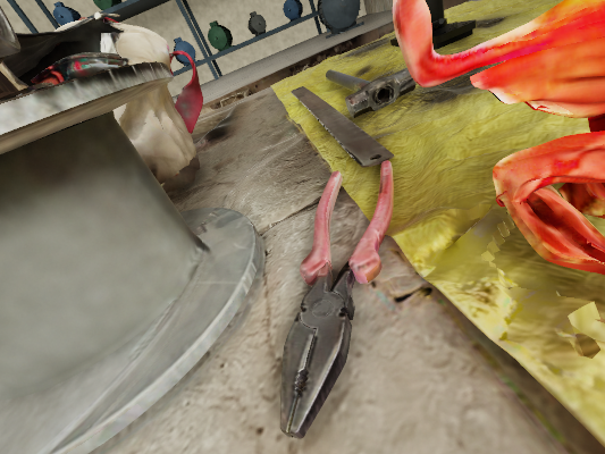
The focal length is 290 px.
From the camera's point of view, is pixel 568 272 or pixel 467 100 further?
pixel 467 100

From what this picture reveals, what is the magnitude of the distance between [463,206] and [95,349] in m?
0.224

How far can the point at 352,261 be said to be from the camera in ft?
0.541

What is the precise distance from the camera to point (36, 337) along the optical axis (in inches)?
6.16

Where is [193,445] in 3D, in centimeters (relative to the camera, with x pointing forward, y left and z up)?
(13.1, 4.8, -9.7)

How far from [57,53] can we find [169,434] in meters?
0.606

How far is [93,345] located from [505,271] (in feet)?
0.710

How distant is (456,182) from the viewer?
0.184m

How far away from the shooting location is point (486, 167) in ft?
0.599

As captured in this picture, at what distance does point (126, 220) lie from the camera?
177mm

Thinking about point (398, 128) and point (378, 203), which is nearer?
point (378, 203)

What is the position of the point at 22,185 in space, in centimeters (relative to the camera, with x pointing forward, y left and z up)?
(14.0, 12.3, 1.8)

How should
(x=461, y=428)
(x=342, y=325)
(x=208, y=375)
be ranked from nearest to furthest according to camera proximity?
(x=461, y=428) → (x=342, y=325) → (x=208, y=375)

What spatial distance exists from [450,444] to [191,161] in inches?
17.92

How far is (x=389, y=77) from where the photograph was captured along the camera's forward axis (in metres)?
0.362

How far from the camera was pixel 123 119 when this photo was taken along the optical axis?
1.139ft

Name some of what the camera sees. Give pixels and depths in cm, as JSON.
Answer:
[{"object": "long saw blade", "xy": [327, 117], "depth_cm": 39.7}, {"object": "red handled pliers", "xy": [321, 363], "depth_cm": 12.3}, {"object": "red cloth", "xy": [603, 82], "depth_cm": 6.9}, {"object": "steel hammer", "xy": [376, 93], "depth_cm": 36.3}]

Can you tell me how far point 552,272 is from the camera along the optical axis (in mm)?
113
